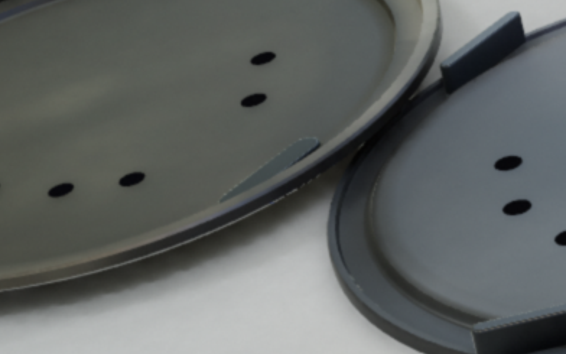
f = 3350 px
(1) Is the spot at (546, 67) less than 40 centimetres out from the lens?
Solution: no
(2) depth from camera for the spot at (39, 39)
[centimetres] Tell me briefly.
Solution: The spot at (39, 39) sits 104.3 centimetres from the camera.
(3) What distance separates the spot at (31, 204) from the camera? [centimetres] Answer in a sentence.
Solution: Relative to the camera, the spot at (31, 204) sits at a depth of 94.2 centimetres.
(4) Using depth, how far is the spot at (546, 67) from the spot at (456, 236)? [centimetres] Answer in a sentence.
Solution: The straight-line distance between the spot at (546, 67) and the spot at (456, 236) is 9.0 centimetres.
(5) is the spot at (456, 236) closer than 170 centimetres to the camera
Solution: yes
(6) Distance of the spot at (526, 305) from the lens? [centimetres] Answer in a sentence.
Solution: The distance between the camera and the spot at (526, 305) comes out to 83.0 centimetres.
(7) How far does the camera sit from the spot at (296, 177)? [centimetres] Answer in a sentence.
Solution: Seen from the camera, the spot at (296, 177) lies at a depth of 89.9 centimetres.
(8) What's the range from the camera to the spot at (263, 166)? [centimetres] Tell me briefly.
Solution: The depth at the spot at (263, 166) is 91.4 centimetres.
